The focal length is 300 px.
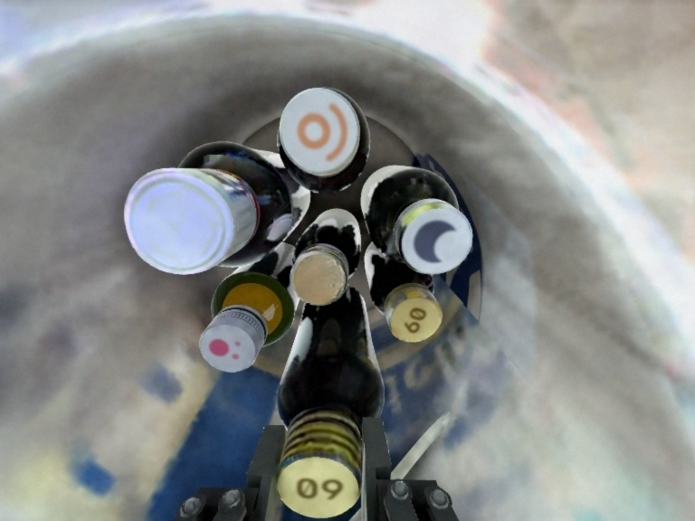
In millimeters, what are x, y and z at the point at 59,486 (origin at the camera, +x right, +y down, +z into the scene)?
(-93, 73, 96)

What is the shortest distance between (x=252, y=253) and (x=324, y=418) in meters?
0.085

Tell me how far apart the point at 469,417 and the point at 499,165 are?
0.109m

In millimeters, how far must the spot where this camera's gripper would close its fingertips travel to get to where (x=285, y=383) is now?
27

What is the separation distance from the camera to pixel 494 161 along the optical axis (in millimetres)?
119

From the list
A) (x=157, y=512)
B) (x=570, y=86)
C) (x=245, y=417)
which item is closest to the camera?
(x=570, y=86)

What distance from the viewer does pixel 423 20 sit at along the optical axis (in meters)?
0.072

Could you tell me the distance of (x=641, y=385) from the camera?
79 millimetres

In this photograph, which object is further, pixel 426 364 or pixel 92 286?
pixel 426 364

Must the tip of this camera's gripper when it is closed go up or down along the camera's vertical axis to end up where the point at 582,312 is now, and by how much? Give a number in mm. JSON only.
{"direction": "up", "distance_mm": 50}

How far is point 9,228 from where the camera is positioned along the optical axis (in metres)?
0.091

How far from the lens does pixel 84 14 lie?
6.4cm

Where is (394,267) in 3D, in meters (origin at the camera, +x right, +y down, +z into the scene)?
(0.027, 0.004, 0.170)

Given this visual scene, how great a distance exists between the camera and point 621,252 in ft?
0.259

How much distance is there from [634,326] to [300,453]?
0.102 m

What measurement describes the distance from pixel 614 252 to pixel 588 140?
0.033m

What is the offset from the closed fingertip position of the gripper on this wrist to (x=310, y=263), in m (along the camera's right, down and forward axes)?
(-0.008, -0.066, 0.029)

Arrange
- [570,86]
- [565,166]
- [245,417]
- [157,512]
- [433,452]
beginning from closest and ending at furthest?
[570,86] < [565,166] < [157,512] < [433,452] < [245,417]

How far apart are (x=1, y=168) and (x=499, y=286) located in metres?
0.185

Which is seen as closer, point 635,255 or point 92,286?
point 635,255

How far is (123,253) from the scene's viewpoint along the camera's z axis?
0.143m

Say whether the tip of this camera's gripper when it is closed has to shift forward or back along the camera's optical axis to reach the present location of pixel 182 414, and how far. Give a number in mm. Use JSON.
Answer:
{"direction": "forward", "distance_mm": 31}

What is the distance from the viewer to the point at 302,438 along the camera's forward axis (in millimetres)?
98

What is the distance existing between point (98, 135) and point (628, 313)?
0.173 meters

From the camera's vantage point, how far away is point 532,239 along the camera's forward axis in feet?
0.386

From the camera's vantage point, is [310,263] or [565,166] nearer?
[565,166]

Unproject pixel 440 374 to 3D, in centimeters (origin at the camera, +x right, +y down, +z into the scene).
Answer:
(5.1, 6.3, 16.2)
